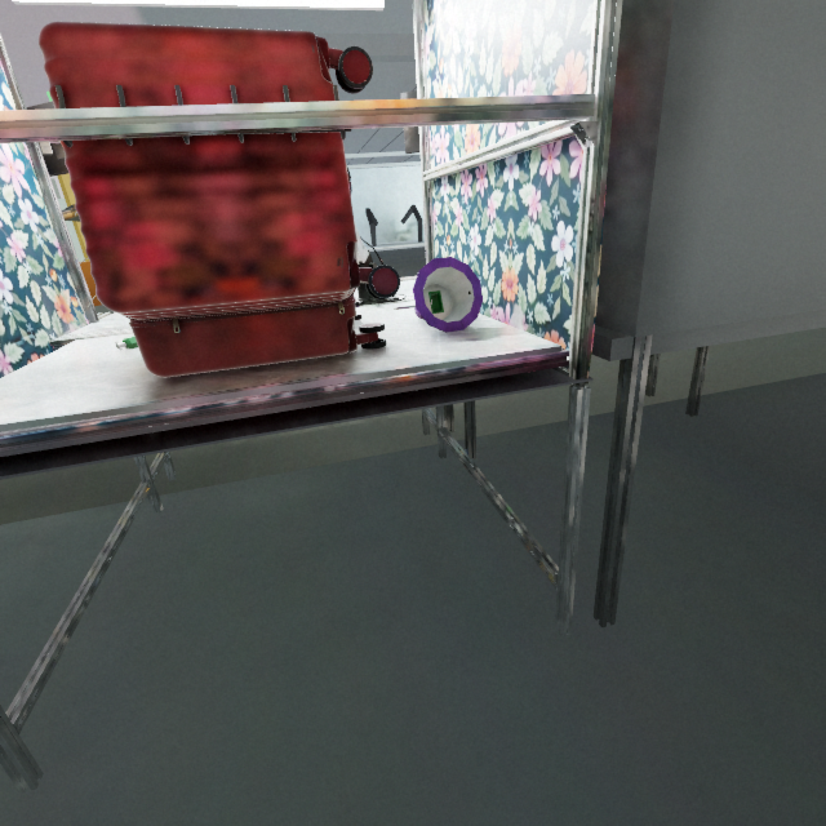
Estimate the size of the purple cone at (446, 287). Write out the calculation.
Actual size ≈ 16.8 cm
Edge pixels: (442, 258), (453, 331)
Size in pixels = √((453 − 442)² + (331 − 258)²) = 74 px
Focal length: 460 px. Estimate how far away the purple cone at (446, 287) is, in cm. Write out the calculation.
Depth = focal length × actual size / size in pixels = 460 × 16.8 / 74 = 104.4 cm
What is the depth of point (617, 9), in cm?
67.3
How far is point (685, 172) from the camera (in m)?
0.788
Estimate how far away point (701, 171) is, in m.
0.795
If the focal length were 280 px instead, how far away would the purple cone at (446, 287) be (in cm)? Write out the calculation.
Depth = focal length × actual size / size in pixels = 280 × 16.8 / 74 = 63.6 cm
